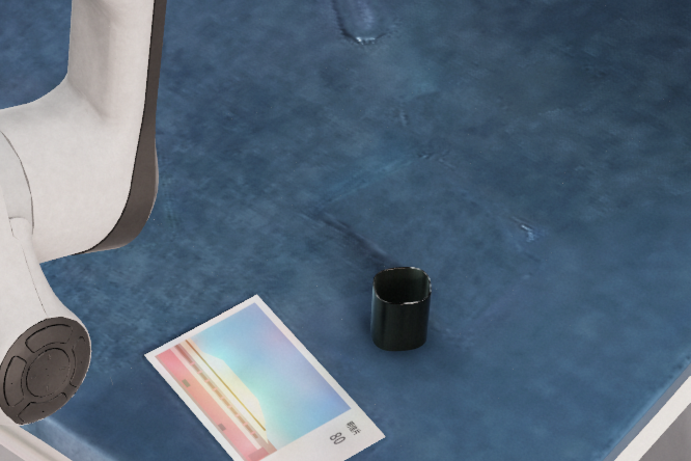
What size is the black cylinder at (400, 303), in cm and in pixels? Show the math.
Physical span ≈ 5.7 cm
Edge pixels: (398, 350), (403, 266)
Span in pixels = √((403 − 398)² + (350 − 266)²) = 84 px
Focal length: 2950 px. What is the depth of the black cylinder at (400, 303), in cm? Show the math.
Distance from the camera = focal length × physical span ÷ span in pixels = 2950 × 5.7 ÷ 84 = 200.2 cm
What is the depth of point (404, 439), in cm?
189.6
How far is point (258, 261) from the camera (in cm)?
199.3
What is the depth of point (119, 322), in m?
1.956
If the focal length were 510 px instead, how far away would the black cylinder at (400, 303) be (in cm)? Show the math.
Distance from the camera = focal length × physical span ÷ span in pixels = 510 × 5.7 ÷ 84 = 34.6 cm
